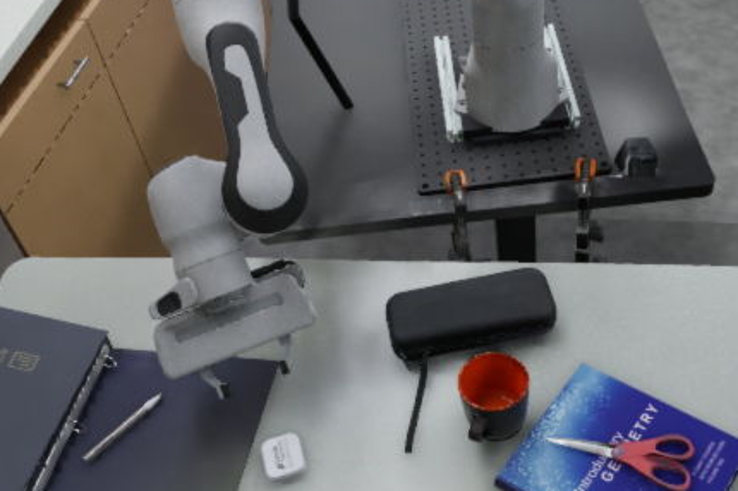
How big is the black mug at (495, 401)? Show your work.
Actual size ≈ 11.2 cm
Endpoints: (491, 352), (499, 441)
Size in the image = √((499 - 491)² + (441 - 352)²) = 89 px
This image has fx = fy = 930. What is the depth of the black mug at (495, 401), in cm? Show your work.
Depth = focal length × actual size / size in the image = 930 × 11.2 / 89 = 117.0 cm
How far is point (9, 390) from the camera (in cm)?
123.2
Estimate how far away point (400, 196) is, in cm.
144.1
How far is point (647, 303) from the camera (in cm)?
131.4
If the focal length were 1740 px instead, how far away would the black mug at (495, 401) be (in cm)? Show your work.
Depth = focal length × actual size / size in the image = 1740 × 11.2 / 89 = 219.0 cm
